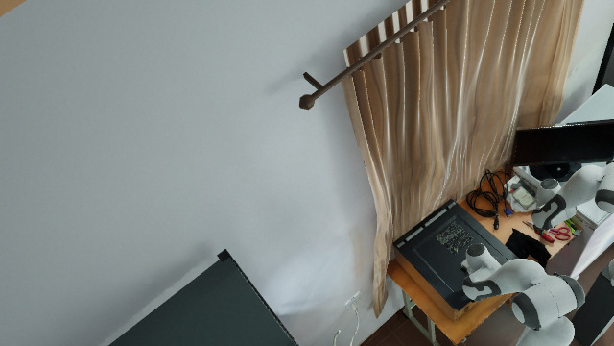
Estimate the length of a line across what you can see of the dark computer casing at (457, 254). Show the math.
Real size ≈ 36.1 cm
Edge pixels: (429, 281), (485, 228)
Size in the image = √((485 − 429)² + (281 − 228)²) = 77 px
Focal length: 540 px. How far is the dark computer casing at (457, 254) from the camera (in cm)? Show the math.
Depth = focal length × real size / size in the image = 540 × 36.1 / 77 = 253.2 cm
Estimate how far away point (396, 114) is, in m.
1.776
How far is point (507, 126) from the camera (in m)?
2.381
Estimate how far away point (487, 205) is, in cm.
270.6
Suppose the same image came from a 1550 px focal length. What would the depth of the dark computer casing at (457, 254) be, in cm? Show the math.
Depth = focal length × real size / size in the image = 1550 × 36.1 / 77 = 726.7 cm
